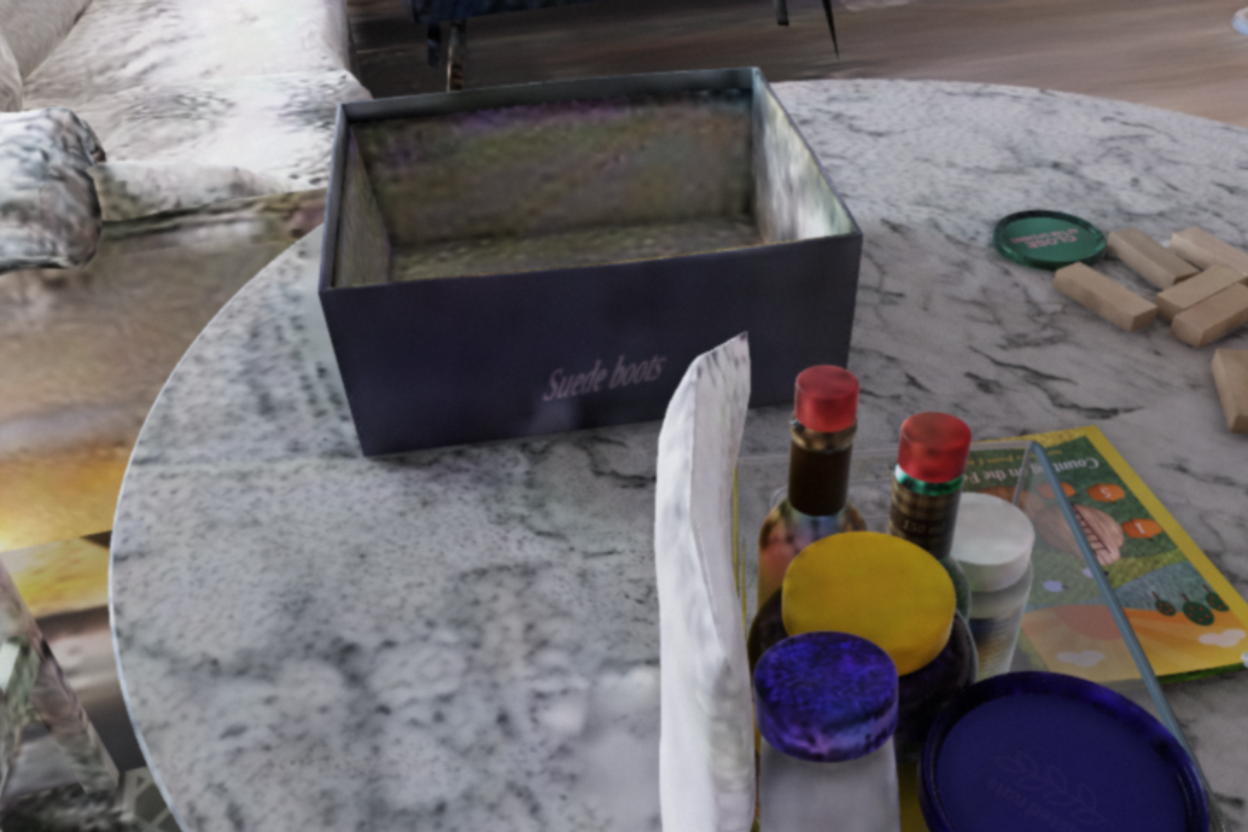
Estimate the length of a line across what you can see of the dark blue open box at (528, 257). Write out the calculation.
Physical size ≈ 31.6 cm
Opposite edges: (318, 284), (852, 217)
Apparent size = √((852 - 318)² + (284 - 217)²) = 538 px
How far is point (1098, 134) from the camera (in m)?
1.024
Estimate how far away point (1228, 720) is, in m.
0.524
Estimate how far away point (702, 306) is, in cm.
64.6
